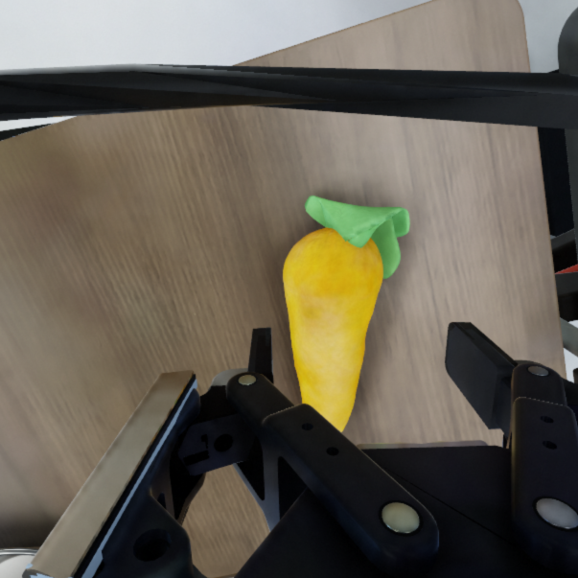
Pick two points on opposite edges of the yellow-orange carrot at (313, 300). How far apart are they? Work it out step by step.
Physical size ≈ 3.8 cm
Endpoints: (284, 291), (369, 319)
Apparent size = √((369 − 284)² + (319 − 291)²) = 89 px
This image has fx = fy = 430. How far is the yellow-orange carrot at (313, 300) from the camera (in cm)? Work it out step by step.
Depth = focal length × physical size / apparent size = 430 × 3.8 / 89 = 18.4 cm
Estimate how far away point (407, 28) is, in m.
0.18
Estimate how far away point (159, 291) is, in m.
0.21
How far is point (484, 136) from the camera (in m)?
0.20
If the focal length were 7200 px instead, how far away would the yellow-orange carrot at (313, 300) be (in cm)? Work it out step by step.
Depth = focal length × physical size / apparent size = 7200 × 3.8 / 89 = 307.4 cm
